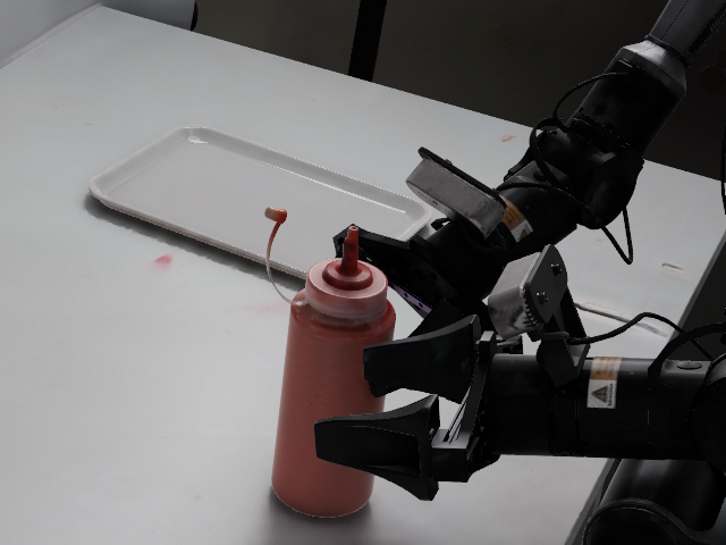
does the point at [219, 84] sit closer to the lens than the point at [229, 233] does
A: Yes
B: No
B
does the point at [418, 176] sit closer to the lens than the point at [596, 261] does
A: Yes
B: No
A
depth from camera for the point at [242, 109]
A: 0.7 m
B: 1.2 m
C: 2.0 m
D: 3.4 m
C
How far does the camera sit from the point at [337, 215]?
A: 1.8 m
B: 3.8 m
C: 7.8 m
A
What is the Euclidean distance between the point at [229, 233] and the point at [219, 84]?
A: 0.7 m
B: 0.3 m
B
What's the distance from my viewpoint to the point at [315, 168]?
A: 5.0 m
B: 3.1 m
C: 1.9 m
C
I need the actual distance from the point at [418, 176] to the point at [242, 109], not the on-screen one.
A: 1.2 m
B: 2.4 m
C: 0.6 m
D: 0.3 m
C
